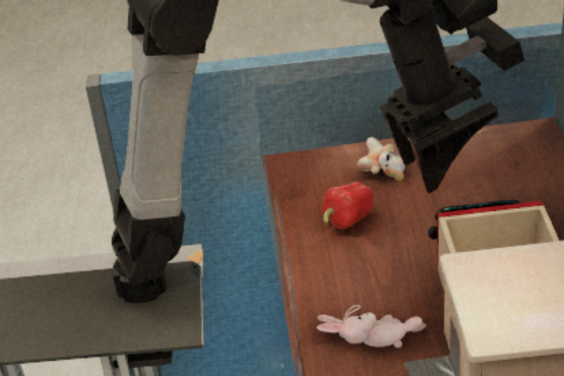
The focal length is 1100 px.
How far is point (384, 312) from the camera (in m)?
1.26
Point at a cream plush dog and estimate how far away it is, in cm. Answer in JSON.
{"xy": [379, 153], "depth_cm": 144.9}
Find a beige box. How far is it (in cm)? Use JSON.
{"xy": [503, 363], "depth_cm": 106.3}
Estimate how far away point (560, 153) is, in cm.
144.0
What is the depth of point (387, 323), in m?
1.21
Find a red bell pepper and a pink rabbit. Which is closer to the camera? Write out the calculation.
Red bell pepper: pixel (352, 210), depth ~ 135.2 cm
Pink rabbit: pixel (379, 337), depth ~ 119.7 cm
Depths: 119.7 < 135.2
Answer: pink rabbit
